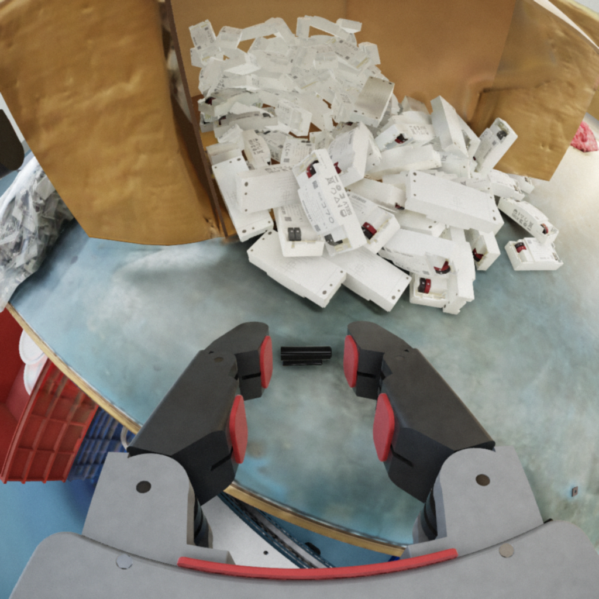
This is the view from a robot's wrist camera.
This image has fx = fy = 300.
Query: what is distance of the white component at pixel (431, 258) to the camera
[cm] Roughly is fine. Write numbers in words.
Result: Twenty-three centimetres
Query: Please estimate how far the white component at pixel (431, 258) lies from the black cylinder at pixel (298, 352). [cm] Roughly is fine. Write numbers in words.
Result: Fourteen centimetres
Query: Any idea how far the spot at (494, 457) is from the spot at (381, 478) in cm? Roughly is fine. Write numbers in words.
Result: Fifteen centimetres
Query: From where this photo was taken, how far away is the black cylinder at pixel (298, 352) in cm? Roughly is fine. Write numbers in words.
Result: Twenty-five centimetres
